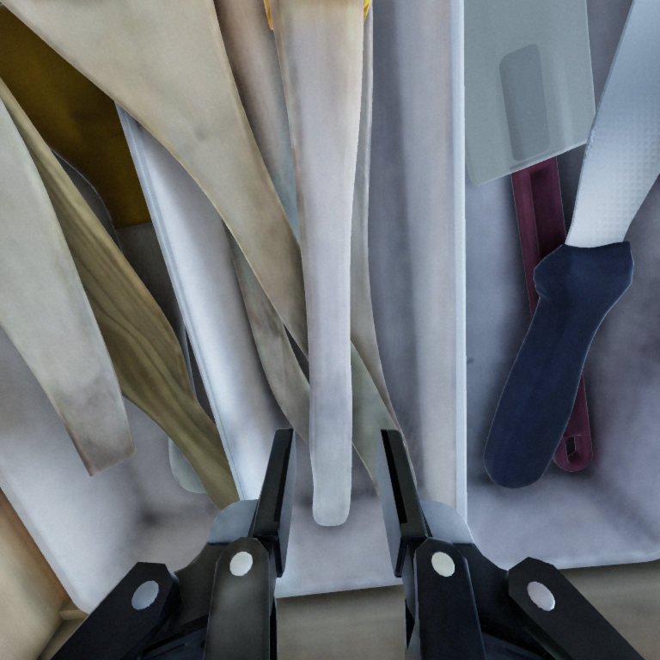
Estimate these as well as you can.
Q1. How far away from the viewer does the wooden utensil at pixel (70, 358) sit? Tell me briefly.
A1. The wooden utensil at pixel (70, 358) has a depth from the camera of 10.1cm.

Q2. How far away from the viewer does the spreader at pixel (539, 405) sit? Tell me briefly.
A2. The spreader at pixel (539, 405) has a depth from the camera of 13.7cm.

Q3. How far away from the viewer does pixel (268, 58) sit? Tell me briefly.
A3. Pixel (268, 58) has a depth from the camera of 8.5cm.

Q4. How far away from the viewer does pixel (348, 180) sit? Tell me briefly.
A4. Pixel (348, 180) has a depth from the camera of 8.5cm.

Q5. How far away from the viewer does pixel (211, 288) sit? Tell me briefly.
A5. Pixel (211, 288) has a depth from the camera of 11.7cm.

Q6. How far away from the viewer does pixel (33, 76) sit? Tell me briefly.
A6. Pixel (33, 76) has a depth from the camera of 11.1cm.

